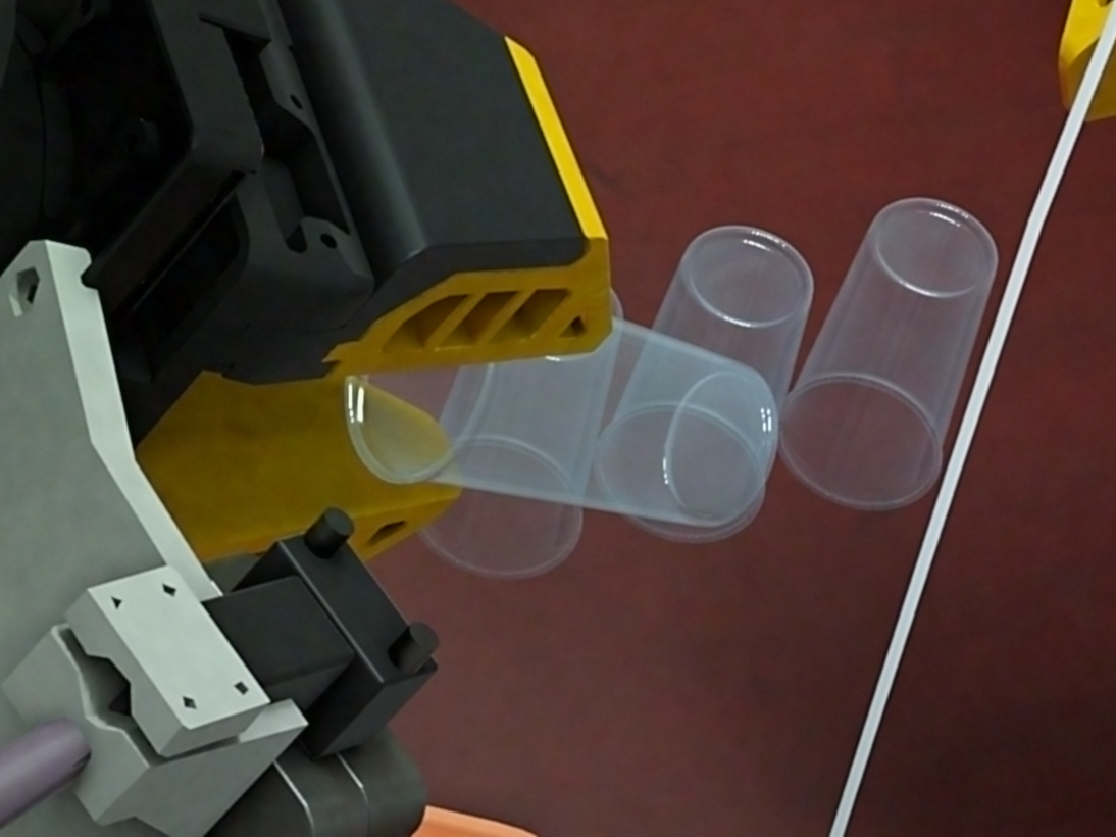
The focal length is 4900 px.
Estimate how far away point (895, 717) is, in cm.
86.0
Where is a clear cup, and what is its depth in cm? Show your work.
Pixel: (891, 297)
Endpoints: (819, 333), (964, 374)
Size in the image = √((964 − 819)² + (374 − 333)²) = 151 px
Physical size ≈ 2.7 cm
Distance from the camera = focal length × physical size / size in the image = 4900 × 2.7 / 151 = 87.6 cm
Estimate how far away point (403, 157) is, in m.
0.599
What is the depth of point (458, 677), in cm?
84.5
